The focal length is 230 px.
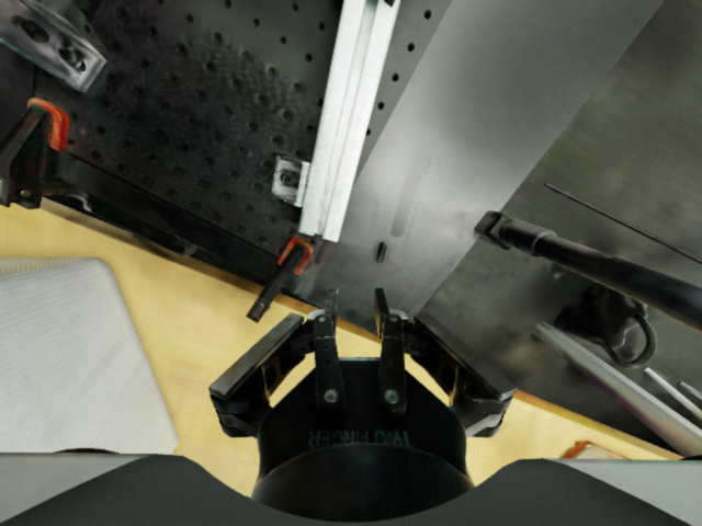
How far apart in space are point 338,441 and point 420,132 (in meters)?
0.262

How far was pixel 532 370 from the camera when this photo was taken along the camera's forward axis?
1291 mm

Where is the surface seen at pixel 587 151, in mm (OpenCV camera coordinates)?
(956, -450, 916)

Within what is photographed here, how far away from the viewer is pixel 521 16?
0.204 meters

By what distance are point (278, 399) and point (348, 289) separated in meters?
0.240

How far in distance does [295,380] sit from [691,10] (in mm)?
1676

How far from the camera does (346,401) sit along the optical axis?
99 millimetres

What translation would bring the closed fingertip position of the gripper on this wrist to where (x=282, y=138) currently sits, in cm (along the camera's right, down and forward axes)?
(-7.3, -15.3, 3.1)

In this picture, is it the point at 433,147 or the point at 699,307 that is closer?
the point at 699,307

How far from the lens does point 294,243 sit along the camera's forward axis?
250mm

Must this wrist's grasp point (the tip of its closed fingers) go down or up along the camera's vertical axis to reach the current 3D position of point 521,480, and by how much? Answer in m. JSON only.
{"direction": "up", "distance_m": 0.018}

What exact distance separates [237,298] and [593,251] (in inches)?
14.56

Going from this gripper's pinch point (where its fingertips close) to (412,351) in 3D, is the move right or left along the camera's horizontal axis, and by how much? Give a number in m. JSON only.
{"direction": "right", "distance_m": 0.035}

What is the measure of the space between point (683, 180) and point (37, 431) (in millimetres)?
1917

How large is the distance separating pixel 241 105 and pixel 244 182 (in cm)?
7.0

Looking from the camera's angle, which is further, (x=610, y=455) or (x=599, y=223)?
(x=599, y=223)

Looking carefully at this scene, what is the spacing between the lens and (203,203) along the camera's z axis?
0.806 ft

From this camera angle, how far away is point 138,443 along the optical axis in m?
0.331

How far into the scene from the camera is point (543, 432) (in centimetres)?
39.3

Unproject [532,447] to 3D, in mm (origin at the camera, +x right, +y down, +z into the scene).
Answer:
(325, 331, 406)

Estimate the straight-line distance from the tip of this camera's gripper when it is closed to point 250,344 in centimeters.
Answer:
23.3

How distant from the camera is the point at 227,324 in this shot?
329mm

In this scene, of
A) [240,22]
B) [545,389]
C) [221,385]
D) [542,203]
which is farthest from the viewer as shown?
[545,389]

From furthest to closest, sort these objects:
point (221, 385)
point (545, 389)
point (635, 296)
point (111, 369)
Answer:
1. point (545, 389)
2. point (111, 369)
3. point (635, 296)
4. point (221, 385)

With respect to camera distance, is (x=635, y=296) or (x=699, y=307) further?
(x=635, y=296)

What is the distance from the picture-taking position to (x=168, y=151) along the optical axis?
9.02 inches

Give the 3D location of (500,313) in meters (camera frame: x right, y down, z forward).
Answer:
(0.774, 0.264, 1.170)
